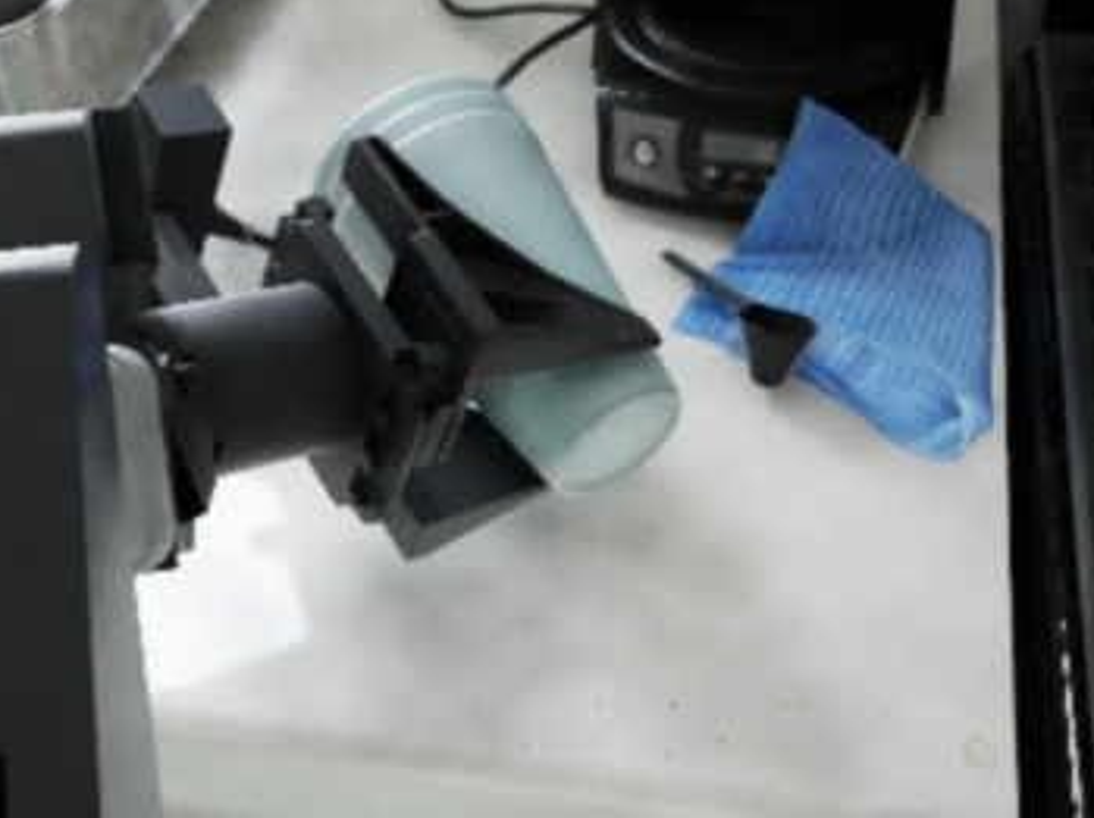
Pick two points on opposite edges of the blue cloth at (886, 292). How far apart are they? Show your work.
True span ≈ 13.3 cm
Edges: (755, 208), (993, 361)
Apparent span = √((993 - 755)² + (361 - 208)²) = 283 px
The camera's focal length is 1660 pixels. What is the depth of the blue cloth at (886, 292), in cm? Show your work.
Depth = focal length · true span / apparent span = 1660 · 13.3 / 283 = 78.0 cm
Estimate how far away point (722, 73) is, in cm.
80.1
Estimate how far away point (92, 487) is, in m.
0.21
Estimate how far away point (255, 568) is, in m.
0.62
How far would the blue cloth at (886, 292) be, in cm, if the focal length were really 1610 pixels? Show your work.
Depth = focal length · true span / apparent span = 1610 · 13.3 / 283 = 75.7 cm
